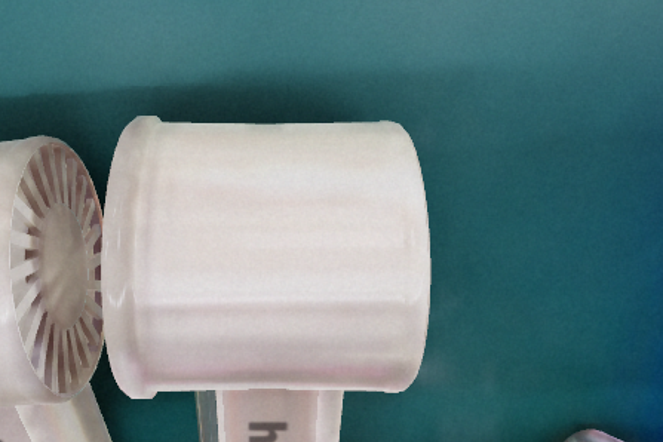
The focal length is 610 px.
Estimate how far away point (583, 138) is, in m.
0.15
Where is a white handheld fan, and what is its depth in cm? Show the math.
Position in the image: (212, 229)
Opposite edges: (110, 362), (421, 362)
Apparent size = 421 - 110 = 311 px
Physical size: about 5.6 cm
Depth = focal length * physical size / apparent size = 610 * 5.6 / 311 = 11.0 cm
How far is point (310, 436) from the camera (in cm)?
14.4
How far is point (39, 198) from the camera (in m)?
0.12
